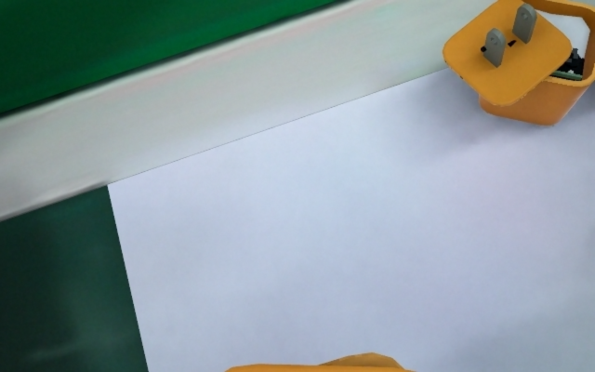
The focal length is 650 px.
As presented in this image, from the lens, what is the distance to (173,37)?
11.03 inches

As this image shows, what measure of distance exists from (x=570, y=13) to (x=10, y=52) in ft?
0.742

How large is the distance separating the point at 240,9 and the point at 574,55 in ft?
0.455

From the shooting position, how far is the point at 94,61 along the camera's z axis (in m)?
0.279

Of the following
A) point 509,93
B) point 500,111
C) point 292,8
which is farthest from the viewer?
point 292,8

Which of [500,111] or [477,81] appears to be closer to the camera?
[477,81]

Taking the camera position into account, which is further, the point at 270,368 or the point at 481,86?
the point at 481,86

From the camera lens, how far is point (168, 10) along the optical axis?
28.5 cm

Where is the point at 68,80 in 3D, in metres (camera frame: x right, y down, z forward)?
(-0.097, -0.045, 0.277)

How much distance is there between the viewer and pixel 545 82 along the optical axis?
0.211m

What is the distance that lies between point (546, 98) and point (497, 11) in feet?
0.110

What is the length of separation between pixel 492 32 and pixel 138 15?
15.8cm

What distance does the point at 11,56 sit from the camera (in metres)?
0.282

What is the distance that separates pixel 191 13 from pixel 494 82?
13.9cm

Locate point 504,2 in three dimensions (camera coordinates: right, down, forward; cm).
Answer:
(6.9, -6.1, 21.7)

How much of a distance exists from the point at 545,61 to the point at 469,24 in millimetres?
27

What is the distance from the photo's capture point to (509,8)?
0.707ft

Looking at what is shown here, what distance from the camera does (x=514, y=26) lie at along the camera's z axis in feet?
0.684

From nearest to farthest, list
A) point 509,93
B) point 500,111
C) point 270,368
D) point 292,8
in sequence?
1. point 270,368
2. point 509,93
3. point 500,111
4. point 292,8

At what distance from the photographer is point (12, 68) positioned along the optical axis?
28.0 cm

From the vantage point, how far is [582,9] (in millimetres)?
218

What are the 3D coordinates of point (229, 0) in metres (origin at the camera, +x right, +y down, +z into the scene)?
(-0.030, -0.081, 0.284)

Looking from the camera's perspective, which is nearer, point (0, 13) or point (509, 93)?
point (509, 93)
